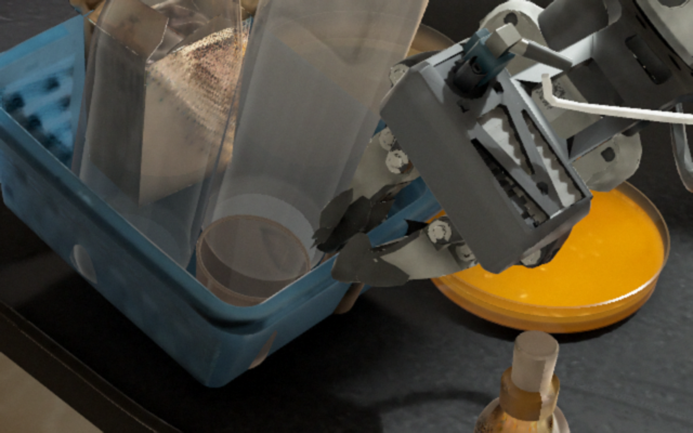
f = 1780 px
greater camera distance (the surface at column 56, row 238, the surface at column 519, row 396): The surface at column 56, row 238.
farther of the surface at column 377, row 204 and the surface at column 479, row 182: The surface at column 377, row 204.
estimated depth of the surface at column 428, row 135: 553 mm.
